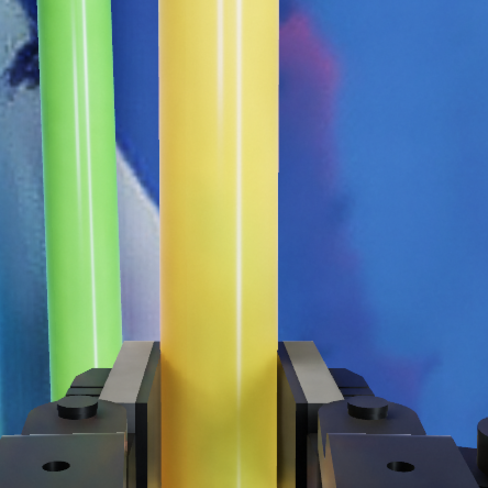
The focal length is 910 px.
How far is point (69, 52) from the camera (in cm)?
22.8
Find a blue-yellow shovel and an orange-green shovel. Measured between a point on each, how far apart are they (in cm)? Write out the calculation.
Blue-yellow shovel: pixel (202, 122), depth ≈ 13.7 cm
Orange-green shovel: pixel (62, 19), depth ≈ 22.8 cm
Difference across the image ≈ 4.7 cm
Depth difference = 22.8 − 13.7 = 9.1 cm
Total distance = √(difference across the image² + depth difference²) = √(4.7² + 9.1²) = 10.2 cm
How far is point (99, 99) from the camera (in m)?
0.231
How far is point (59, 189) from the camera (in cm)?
22.9
